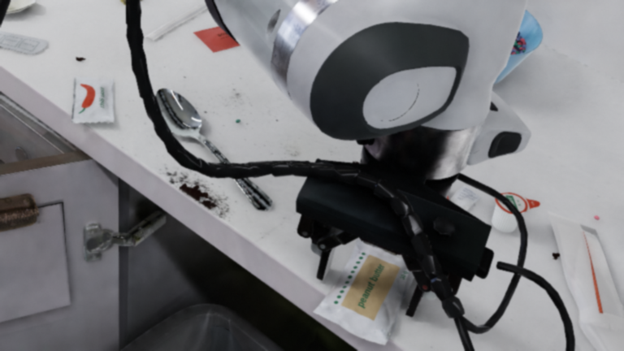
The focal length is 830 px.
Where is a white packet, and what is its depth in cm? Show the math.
Location: (353, 307)
Edges: (340, 276), (399, 308)
Span in pixels = sqrt((399 - 340)**2 + (308 - 276)**2) = 67 px
Real span ~ 6.1 cm
Depth = focal length * real span / span in pixels = 830 * 6.1 / 67 = 75.6 cm
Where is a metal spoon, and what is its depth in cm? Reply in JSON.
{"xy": [184, 125], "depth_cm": 89.0}
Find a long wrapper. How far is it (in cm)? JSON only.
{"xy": [582, 258], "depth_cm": 81.1}
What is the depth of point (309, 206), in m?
0.58
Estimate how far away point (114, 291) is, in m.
1.04
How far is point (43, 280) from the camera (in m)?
0.96
